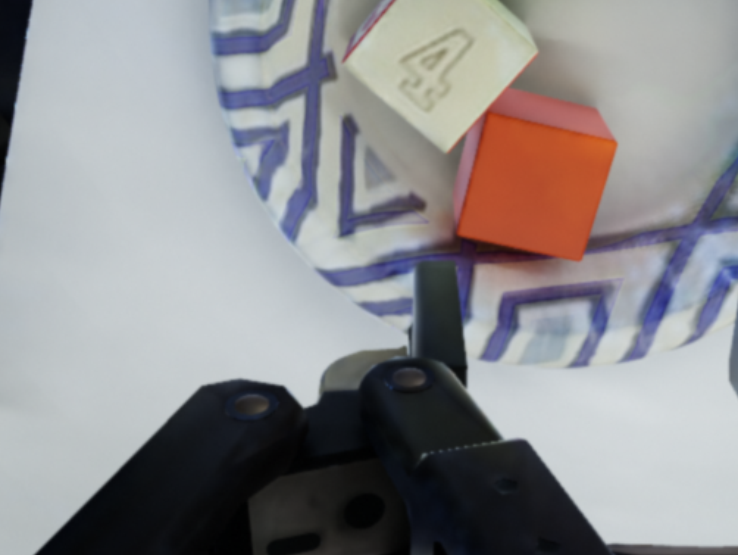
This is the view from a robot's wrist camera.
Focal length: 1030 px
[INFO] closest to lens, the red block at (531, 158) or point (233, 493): point (233, 493)
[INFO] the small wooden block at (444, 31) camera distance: 22 cm
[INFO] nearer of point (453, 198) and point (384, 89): point (384, 89)
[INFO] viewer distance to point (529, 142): 22 cm
